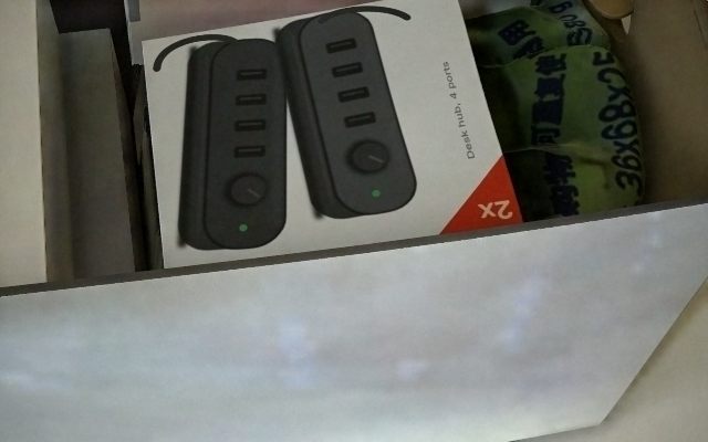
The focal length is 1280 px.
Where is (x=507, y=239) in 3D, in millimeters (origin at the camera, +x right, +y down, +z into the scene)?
(47, 6, 397)

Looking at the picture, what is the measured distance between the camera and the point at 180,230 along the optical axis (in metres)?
0.439

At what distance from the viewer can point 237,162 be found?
0.454 m

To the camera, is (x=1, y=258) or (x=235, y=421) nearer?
(x=1, y=258)

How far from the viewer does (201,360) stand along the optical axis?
0.448 m

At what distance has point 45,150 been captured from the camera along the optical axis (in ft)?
1.466

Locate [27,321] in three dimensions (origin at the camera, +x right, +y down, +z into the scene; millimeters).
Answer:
(-101, 31, 395)

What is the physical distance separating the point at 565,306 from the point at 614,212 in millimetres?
72

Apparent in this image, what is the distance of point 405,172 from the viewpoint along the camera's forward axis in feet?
1.465

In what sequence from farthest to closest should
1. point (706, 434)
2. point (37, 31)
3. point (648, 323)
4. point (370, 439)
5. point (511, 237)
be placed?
point (706, 434) → point (370, 439) → point (648, 323) → point (37, 31) → point (511, 237)

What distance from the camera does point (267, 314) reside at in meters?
0.418

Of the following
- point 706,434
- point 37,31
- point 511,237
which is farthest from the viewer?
point 706,434

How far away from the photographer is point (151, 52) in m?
0.484

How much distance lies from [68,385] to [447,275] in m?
0.143

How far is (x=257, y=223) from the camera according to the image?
43.9 centimetres

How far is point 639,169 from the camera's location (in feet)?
1.602

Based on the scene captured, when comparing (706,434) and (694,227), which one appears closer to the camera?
(694,227)

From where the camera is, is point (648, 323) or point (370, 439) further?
point (370, 439)

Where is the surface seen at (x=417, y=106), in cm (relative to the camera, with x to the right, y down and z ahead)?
(2.3, -4.1, 46.2)

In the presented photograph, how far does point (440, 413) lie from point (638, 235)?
0.175 metres

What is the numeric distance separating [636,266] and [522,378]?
11.0cm

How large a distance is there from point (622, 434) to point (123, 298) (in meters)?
0.334

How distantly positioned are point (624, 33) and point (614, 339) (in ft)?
0.411
